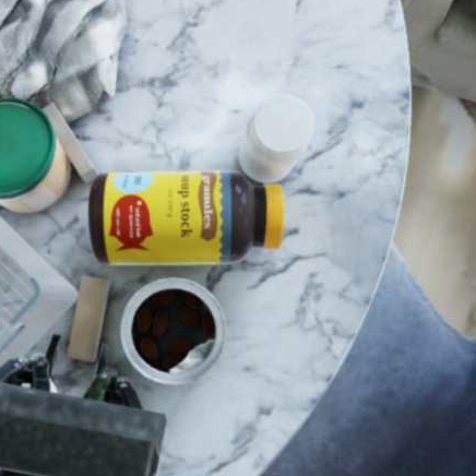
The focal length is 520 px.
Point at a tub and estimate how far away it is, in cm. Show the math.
Position in the image: (210, 354)
Opposite edges: (173, 278), (173, 384)
Size in pixels = 384 - 278 = 106 px
Physical size ≈ 8.5 cm
Depth = focal length * physical size / size in pixels = 520 * 8.5 / 106 = 41.7 cm
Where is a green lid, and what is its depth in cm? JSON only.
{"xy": [7, 157], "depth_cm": 43.6}
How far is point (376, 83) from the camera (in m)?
0.50
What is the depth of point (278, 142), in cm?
40.0
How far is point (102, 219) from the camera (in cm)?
41.6
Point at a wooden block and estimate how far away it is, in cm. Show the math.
Position in the image: (79, 349)
Opposite edges: (80, 360), (96, 278)
Size in pixels = sqrt((96 - 80)^2 + (360 - 278)^2) = 84 px
Physical size ≈ 7.5 cm
Depth = focal length * physical size / size in pixels = 520 * 7.5 / 84 = 46.4 cm
